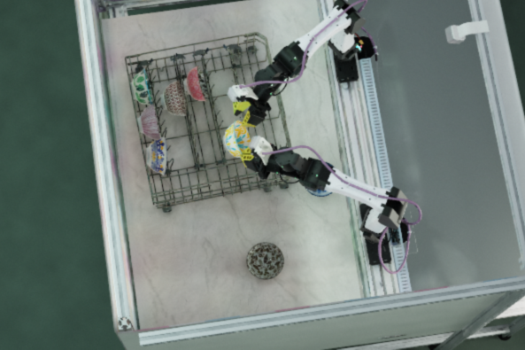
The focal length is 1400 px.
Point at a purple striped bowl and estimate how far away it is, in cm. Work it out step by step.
Position in the image: (151, 127)
Edges: (145, 109), (150, 138)
Size in pixels = sqrt((150 - 145)^2 + (138 - 109)^2) = 29 px
True size ≈ 9.4 cm
Depth = focal length * true size / size in pixels = 1400 * 9.4 / 29 = 453.8 cm
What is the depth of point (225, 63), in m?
4.624
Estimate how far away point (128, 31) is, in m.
4.649
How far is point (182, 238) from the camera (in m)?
4.452
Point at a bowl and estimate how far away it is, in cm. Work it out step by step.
Position in the image: (198, 89)
Edges: (191, 69), (197, 100)
Size in pixels = sqrt((197 - 191)^2 + (100 - 69)^2) = 32 px
True size ≈ 10.0 cm
Depth = focal length * true size / size in pixels = 1400 * 10.0 / 32 = 437.5 cm
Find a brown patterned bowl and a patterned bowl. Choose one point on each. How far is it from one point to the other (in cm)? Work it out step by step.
Brown patterned bowl: at (174, 96), depth ≈ 442.6 cm
Patterned bowl: at (262, 264), depth ≈ 442.3 cm
Difference across the image ≈ 59.8 cm
Depth difference = 442.6 - 442.3 = 0.3 cm
Total distance = sqrt(difference across the image^2 + depth difference^2) = sqrt(59.8^2 + 0.3^2) = 59.8 cm
